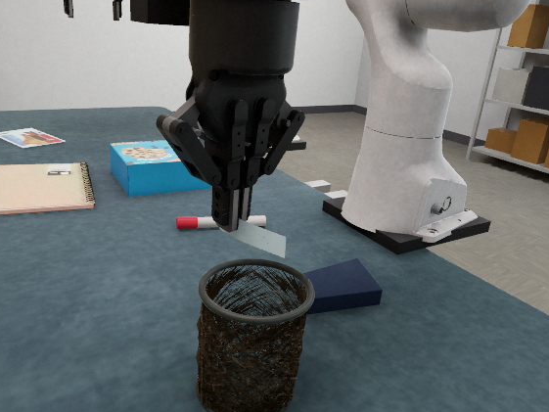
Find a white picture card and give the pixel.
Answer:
(25, 141)

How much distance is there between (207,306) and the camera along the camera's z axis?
34.4cm

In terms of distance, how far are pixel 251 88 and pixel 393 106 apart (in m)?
0.352

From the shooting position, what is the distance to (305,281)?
0.385m

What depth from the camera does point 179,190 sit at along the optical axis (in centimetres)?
82.4

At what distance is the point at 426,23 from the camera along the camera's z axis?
2.049 ft

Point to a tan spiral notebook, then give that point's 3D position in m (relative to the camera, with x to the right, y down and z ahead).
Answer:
(68, 183), at (-0.340, -0.037, 0.794)

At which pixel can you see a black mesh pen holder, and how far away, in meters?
(246,383), 0.353 meters

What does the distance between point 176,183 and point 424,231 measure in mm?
408

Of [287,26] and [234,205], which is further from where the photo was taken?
[234,205]

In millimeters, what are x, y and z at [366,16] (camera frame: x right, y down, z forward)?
(124, -256, 655)

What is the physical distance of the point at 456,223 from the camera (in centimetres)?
73.3

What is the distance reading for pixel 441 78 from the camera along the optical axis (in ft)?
2.088

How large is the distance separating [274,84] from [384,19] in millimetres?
348

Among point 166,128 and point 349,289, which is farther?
point 349,289

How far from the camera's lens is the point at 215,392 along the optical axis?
36.4 centimetres

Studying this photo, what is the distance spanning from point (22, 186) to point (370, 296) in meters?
0.573

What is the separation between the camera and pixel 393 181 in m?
0.676

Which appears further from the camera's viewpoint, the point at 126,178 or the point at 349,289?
the point at 126,178

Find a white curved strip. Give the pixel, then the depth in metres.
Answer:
[271, 238], 0.369 metres

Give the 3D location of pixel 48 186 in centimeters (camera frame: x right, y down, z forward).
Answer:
(-36.5, -3.2, 77.4)
